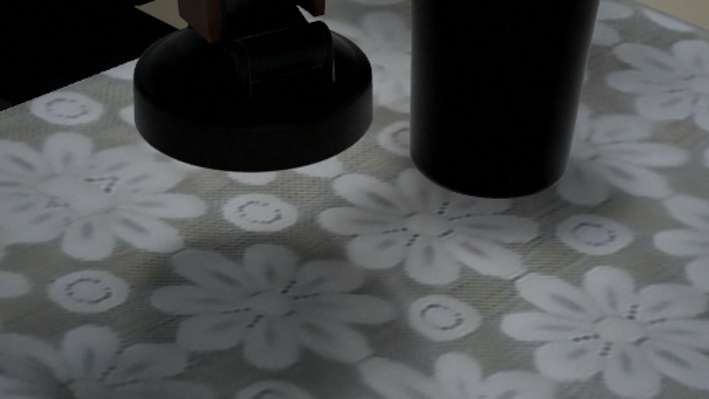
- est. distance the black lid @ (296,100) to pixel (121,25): 153 cm.
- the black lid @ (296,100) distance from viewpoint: 106 cm.
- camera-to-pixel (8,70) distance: 247 cm.
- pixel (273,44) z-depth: 105 cm.
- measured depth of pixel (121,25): 257 cm.
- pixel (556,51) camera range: 116 cm.
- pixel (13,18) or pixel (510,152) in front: Pixel (510,152).
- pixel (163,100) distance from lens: 106 cm.
